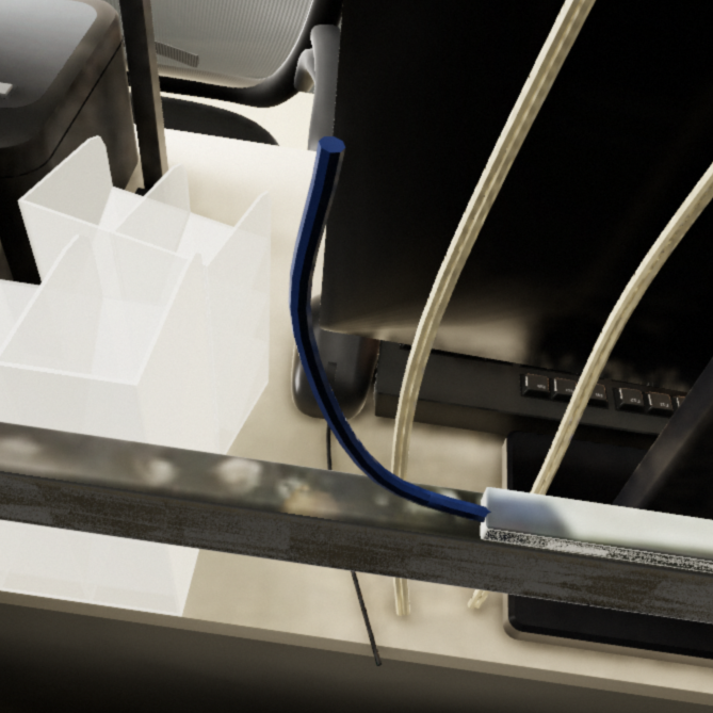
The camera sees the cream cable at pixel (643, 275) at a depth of 31 centimetres.
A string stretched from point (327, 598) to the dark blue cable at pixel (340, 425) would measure 24 centimetres.
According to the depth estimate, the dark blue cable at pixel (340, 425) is 23 centimetres from the camera.
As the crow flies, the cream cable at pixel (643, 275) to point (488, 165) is 9 centimetres.
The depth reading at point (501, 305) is 37 centimetres.
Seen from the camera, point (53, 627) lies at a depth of 48 centimetres.
